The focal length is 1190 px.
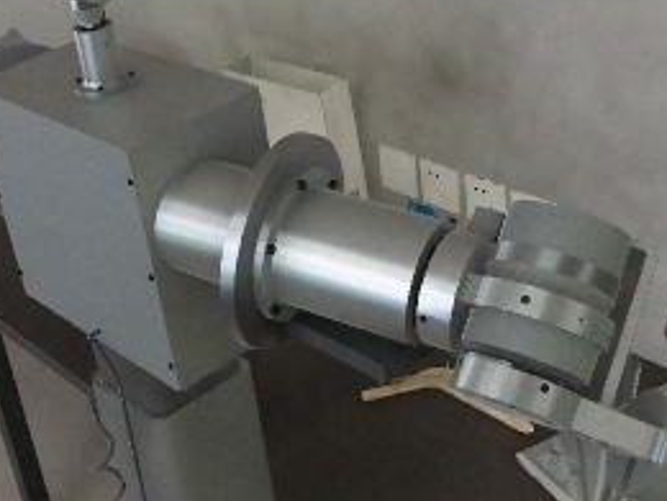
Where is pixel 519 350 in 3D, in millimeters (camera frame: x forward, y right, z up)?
(1018, 152, -82)

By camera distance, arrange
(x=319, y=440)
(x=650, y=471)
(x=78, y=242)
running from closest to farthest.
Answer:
(x=650, y=471), (x=78, y=242), (x=319, y=440)

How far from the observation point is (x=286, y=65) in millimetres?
2199

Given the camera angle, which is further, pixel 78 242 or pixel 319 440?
pixel 319 440

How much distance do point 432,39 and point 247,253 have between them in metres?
0.95

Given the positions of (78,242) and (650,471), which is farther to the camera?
(78,242)

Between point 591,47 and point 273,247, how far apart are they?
0.80 metres

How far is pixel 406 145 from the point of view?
6.902 ft

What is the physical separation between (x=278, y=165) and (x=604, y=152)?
0.82m

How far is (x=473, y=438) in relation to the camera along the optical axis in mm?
1794

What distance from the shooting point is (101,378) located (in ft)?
4.80

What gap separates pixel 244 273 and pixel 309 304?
7.1 cm

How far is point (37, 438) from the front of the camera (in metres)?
3.09

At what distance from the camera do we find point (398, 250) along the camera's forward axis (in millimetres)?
1073

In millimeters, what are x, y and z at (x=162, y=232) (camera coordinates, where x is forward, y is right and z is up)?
(1168, -168, 17)

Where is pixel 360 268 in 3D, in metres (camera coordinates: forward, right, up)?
(1.081, 0.023, -0.016)

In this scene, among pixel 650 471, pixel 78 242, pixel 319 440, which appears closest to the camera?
pixel 650 471

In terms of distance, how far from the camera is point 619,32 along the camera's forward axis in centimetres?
167.7

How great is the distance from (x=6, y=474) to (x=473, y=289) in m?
2.20

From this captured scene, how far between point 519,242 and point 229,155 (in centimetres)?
32.3

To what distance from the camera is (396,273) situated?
1.07m

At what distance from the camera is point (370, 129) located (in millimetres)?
2157
